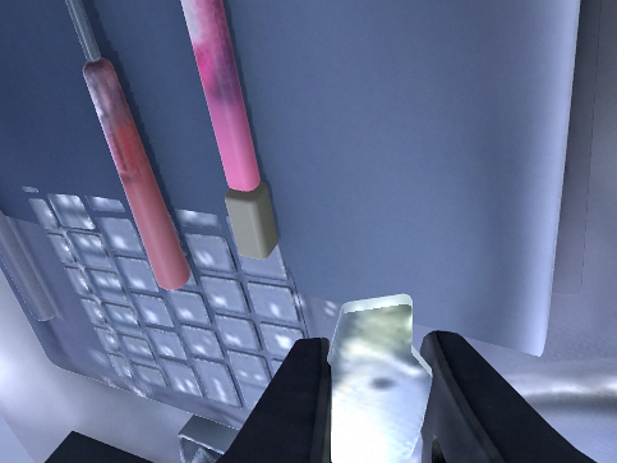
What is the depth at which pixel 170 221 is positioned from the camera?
0.214 metres

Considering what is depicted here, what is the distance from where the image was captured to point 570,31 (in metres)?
0.123

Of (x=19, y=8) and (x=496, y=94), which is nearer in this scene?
(x=496, y=94)

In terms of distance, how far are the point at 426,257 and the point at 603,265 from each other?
0.147 feet

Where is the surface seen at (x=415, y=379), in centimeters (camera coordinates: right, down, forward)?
(1.4, 1.9, 8.5)

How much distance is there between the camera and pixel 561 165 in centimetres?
14.3

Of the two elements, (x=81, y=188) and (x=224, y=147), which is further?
(x=81, y=188)

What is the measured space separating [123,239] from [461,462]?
190mm

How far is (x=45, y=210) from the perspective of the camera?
24.9cm

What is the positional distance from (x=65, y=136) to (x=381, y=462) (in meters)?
0.157

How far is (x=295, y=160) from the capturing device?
0.177 meters

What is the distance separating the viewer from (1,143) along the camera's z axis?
0.767 ft

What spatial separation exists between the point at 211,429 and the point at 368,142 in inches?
7.40

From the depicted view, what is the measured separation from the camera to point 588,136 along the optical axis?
141 millimetres

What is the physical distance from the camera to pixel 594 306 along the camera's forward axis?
16.6 cm

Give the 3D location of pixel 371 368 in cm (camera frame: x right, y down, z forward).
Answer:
(0.8, 1.8, 8.4)
